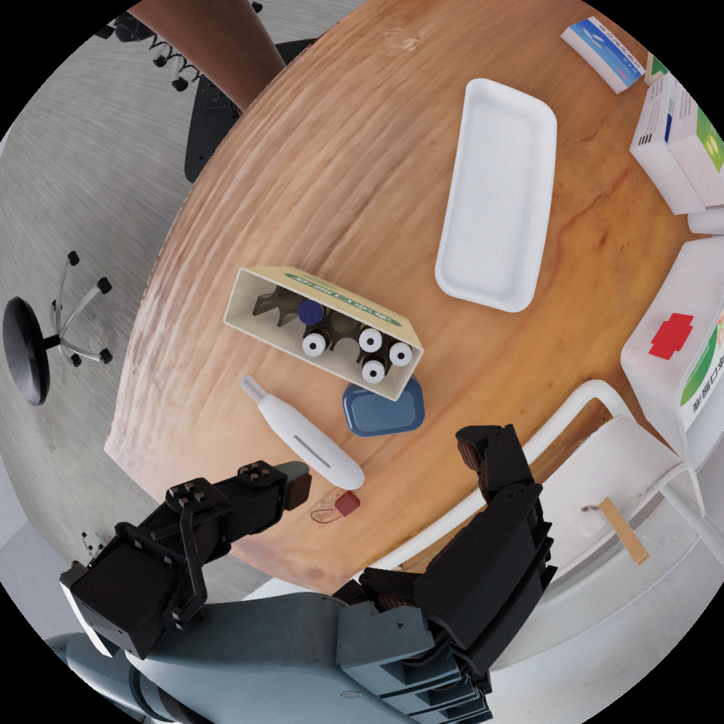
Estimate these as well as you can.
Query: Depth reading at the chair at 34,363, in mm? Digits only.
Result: 654
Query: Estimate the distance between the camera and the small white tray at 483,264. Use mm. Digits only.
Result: 202
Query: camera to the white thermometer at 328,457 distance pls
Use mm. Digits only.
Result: 248
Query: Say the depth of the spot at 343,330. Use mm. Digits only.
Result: 166
